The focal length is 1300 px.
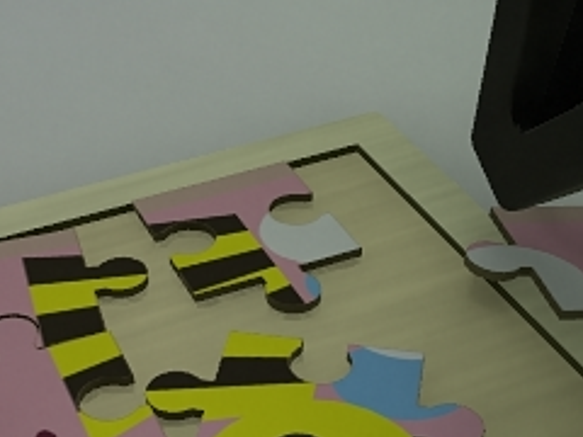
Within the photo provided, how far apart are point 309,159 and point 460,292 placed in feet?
0.147

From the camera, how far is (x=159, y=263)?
216 millimetres

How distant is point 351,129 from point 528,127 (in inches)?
2.15

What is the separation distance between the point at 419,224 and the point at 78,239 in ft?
0.190

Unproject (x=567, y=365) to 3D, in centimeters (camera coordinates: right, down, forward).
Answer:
(4.0, 2.2, 19.5)

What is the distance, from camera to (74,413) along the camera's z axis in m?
0.183

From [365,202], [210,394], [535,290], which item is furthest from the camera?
[365,202]

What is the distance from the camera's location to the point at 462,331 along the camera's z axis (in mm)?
201

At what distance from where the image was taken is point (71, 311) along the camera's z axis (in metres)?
0.202

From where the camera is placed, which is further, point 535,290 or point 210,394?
point 535,290

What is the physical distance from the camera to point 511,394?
190 mm

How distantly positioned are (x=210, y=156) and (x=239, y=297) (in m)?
0.040

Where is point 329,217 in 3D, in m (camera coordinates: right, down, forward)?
(0.006, 0.000, 0.223)

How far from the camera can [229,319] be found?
20.4 cm

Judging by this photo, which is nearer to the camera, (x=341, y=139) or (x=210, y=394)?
(x=210, y=394)

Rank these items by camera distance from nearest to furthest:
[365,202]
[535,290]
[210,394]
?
[210,394]
[535,290]
[365,202]

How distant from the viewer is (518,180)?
19.9 cm

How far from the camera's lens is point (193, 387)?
18.8cm

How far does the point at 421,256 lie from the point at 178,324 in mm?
43

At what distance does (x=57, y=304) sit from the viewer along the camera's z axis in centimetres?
20.4

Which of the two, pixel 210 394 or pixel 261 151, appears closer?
pixel 210 394

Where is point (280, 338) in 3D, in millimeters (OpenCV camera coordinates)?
(-2, 18, 197)
